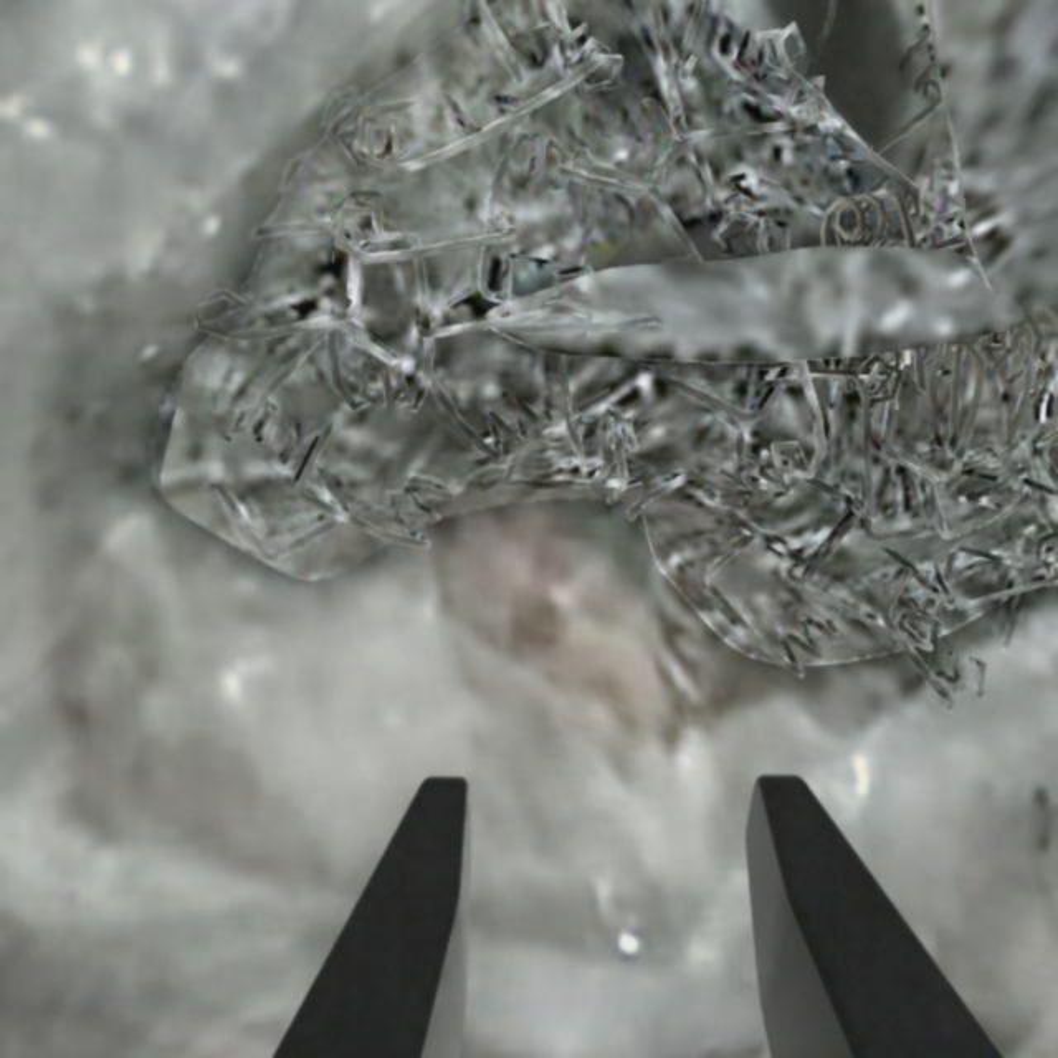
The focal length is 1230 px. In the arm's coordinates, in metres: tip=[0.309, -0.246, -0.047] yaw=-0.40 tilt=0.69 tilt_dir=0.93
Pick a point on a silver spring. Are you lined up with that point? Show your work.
Silver spring: pixel (848, 204)
Where the gripper would land, going straight down: (517, 716)
Offset right in the image ≈ 0.039 m
Offset up in the image ≈ 0.067 m
Image right, in the arm's axes = (cos(yaw), sin(yaw)) = (cos(-0.40), sin(-0.40)) = (0.921, -0.389)
Image up, in the arm's axes = (-sin(yaw), cos(yaw)) = (0.389, 0.921)
Move = offset right × image right + offset up × image up = 0.039 × (0.921, -0.389) + 0.067 × (0.389, 0.921) = (0.062, 0.047) m
Target = tip + move = (0.309, -0.246) + (0.062, 0.047) = (0.371, -0.199) m
Distance to move = √(0.062² + 0.047²) = 0.078 m
Lined up (within 0.02 m)? 0.078 ≥ 0.02, so no
